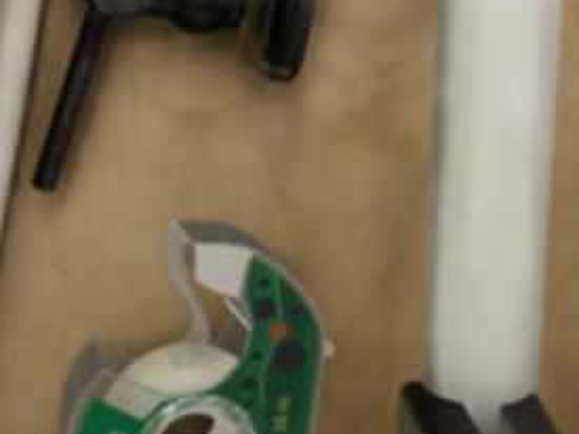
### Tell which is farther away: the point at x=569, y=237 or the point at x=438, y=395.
The point at x=569, y=237

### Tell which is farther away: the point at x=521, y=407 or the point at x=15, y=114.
The point at x=15, y=114

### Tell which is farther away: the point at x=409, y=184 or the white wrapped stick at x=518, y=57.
The point at x=409, y=184

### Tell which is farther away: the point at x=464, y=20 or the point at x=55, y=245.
The point at x=55, y=245

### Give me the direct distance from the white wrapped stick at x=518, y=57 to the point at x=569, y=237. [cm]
21.5 centimeters

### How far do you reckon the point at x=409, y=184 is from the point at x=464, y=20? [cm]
18.6 centimeters

